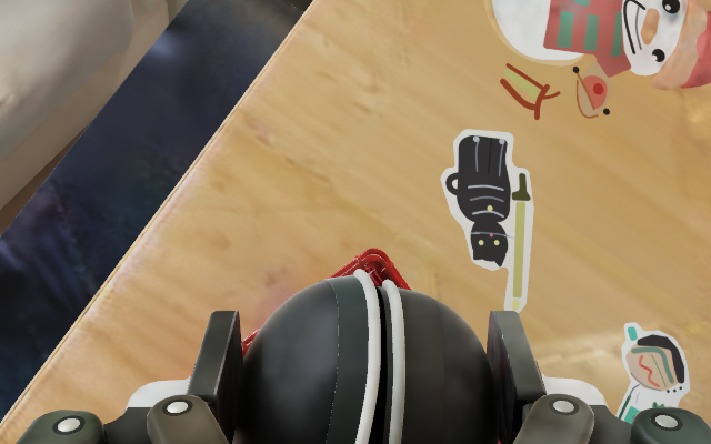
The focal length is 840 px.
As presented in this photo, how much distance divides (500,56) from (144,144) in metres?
0.585

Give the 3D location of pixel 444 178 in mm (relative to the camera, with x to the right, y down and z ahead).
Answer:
(46, -22, 429)

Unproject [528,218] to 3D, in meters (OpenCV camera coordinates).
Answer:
(0.089, -0.002, 0.434)

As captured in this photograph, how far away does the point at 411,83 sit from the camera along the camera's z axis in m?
0.435

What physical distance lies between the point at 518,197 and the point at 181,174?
581 millimetres

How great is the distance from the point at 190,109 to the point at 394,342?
2.694ft

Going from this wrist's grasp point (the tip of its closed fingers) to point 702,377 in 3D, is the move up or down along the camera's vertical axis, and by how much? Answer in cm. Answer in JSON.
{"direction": "down", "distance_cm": 5.2}

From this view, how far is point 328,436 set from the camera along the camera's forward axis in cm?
17.2

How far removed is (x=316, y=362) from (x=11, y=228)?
0.809 meters

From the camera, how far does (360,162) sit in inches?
16.64

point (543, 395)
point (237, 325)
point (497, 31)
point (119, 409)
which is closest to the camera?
point (543, 395)

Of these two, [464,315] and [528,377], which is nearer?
[528,377]

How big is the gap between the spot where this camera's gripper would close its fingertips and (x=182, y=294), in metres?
0.200

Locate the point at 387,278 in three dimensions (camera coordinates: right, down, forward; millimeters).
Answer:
(12, 22, 327)

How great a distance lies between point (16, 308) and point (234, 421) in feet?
2.522

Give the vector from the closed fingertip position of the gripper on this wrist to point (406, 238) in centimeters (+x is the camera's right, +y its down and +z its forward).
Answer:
(2.3, -2.1, 20.6)

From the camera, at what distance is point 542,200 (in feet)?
1.433

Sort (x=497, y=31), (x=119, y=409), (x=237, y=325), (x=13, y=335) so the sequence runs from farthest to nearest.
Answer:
(x=13, y=335), (x=497, y=31), (x=119, y=409), (x=237, y=325)

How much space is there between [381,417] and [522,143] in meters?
0.293

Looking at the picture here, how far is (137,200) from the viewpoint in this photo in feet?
3.048

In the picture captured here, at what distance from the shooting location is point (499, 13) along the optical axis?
0.451 meters

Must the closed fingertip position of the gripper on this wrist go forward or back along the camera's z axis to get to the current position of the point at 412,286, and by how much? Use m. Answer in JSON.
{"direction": "forward", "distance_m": 0.202}

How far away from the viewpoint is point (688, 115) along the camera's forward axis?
460mm

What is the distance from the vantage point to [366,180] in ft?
1.383

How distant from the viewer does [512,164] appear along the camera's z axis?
437mm

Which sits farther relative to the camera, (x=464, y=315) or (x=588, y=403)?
(x=464, y=315)
